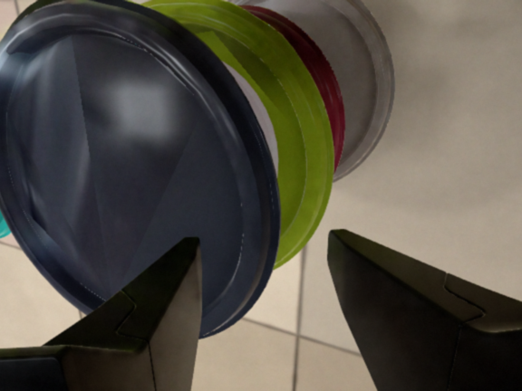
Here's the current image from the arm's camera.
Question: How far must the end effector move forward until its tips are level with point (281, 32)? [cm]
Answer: 13.1cm

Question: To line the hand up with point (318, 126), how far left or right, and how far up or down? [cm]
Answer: Right 2.9cm / up 2.1cm

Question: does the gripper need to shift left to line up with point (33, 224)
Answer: Yes

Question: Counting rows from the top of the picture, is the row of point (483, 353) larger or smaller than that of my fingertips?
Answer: Larger

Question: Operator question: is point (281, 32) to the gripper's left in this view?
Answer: No

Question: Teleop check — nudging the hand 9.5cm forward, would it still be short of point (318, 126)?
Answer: No

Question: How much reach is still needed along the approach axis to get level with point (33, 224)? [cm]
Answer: 7.2cm

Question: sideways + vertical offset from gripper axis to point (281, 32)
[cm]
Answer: Right 2.2cm / up 5.8cm

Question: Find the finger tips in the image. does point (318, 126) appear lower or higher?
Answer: Higher

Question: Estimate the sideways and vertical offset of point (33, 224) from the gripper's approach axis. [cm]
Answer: Left 9.7cm / down 2.5cm

